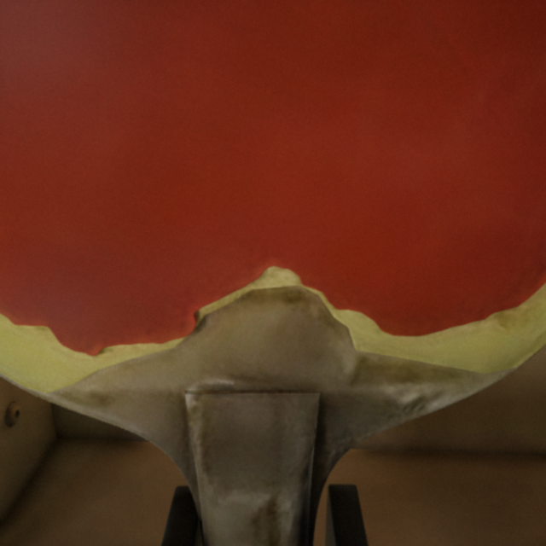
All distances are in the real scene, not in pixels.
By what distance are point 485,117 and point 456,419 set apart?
0.220 meters

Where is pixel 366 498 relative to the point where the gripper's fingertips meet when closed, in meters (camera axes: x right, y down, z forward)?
(0.047, 0.048, 0.115)

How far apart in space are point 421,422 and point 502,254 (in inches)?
7.87

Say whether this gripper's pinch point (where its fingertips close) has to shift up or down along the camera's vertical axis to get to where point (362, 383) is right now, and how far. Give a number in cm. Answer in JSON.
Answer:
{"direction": "up", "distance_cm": 3.9}

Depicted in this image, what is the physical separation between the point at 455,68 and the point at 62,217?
0.071m

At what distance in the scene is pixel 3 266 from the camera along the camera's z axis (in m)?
0.092

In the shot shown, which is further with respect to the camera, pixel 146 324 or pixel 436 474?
pixel 436 474

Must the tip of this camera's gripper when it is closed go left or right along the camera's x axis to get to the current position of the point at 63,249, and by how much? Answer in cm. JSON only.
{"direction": "left", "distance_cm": 3.6}

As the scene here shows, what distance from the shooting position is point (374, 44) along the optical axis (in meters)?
0.080

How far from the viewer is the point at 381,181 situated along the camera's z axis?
87 mm

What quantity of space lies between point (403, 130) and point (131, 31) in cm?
4.6

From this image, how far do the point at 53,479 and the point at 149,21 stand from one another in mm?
244

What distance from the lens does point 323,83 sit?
0.268ft

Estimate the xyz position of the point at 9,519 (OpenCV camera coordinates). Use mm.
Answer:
(-120, 113, 231)

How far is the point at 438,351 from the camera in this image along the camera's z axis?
100mm

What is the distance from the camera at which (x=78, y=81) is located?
0.267 ft

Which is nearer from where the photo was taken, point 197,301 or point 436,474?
point 197,301

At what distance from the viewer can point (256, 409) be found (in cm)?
10.3

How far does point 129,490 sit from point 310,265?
0.205 meters

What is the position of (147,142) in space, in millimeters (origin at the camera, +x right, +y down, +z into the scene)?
(-21, -22, 85)

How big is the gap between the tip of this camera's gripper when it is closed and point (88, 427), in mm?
180

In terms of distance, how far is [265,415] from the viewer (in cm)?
10.3

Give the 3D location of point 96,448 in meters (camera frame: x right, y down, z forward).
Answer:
(-0.096, 0.095, 0.275)

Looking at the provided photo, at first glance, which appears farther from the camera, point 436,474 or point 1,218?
point 436,474

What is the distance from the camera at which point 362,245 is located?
0.298 feet
